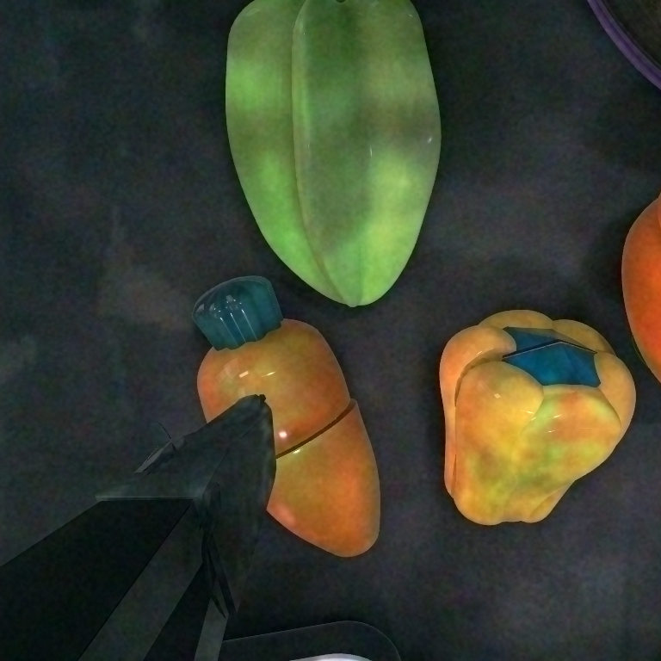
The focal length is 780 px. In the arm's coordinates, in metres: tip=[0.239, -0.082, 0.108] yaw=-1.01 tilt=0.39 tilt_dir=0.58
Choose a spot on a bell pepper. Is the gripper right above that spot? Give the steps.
Bell pepper: at (503, 394)
Spot straight below the gripper: (461, 253)
Offset right in the image ~ 0.009 m
Offset up in the image ~ -0.023 m
Image right, in the arm's axes = (cos(yaw), sin(yaw)) = (cos(-1.01), sin(-1.01)) = (0.532, -0.847)
Image up, in the arm's axes = (-sin(yaw), cos(yaw)) = (0.847, 0.532)
Move = offset right * image right + offset up * image up = 0.009 * (0.532, -0.847) + (-0.023) * (0.847, 0.532) = (-0.015, -0.020) m
Goal = tip + move = (0.239, -0.082) + (-0.015, -0.020) = (0.224, -0.102) m
Length of the move = sqrt((-0.015)**2 + (-0.020)**2) = 0.025 m
Lined up (within 0.02 m)? 0.025 >= 0.02, so no
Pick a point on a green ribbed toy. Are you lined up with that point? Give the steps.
Green ribbed toy: at (355, 125)
Spot straight below the gripper: (461, 253)
Offset right in the image ~ -0.024 m
Offset up in the image ~ 0.037 m
Image right, in the arm's axes = (cos(yaw), sin(yaw)) = (cos(-1.01), sin(-1.01)) = (0.532, -0.847)
Image up, in the arm's axes = (-sin(yaw), cos(yaw)) = (0.847, 0.532)
Move = offset right * image right + offset up * image up = -0.024 * (0.532, -0.847) + 0.037 * (0.847, 0.532) = (0.019, 0.040) m
Goal = tip + move = (0.239, -0.082) + (0.019, 0.040) = (0.258, -0.042) m
Length of the move = sqrt(0.019**2 + 0.040**2) = 0.044 m
Lined up (within 0.02 m)? 0.044 >= 0.02, so no
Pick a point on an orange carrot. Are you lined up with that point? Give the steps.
Orange carrot: at (295, 390)
Spot straight below the gripper: (461, 253)
Offset right in the image ~ -0.041 m
Offset up in the image ~ -0.028 m
Image right, in the arm's axes = (cos(yaw), sin(yaw)) = (cos(-1.01), sin(-1.01)) = (0.532, -0.847)
Image up, in the arm's axes = (-sin(yaw), cos(yaw)) = (0.847, 0.532)
Move = offset right * image right + offset up * image up = -0.041 * (0.532, -0.847) + (-0.028) * (0.847, 0.532) = (-0.046, 0.020) m
Goal = tip + move = (0.239, -0.082) + (-0.046, 0.020) = (0.193, -0.062) m
Length of the move = sqrt((-0.046)**2 + 0.020**2) = 0.050 m
Lined up (within 0.02 m)? 0.050 >= 0.02, so no
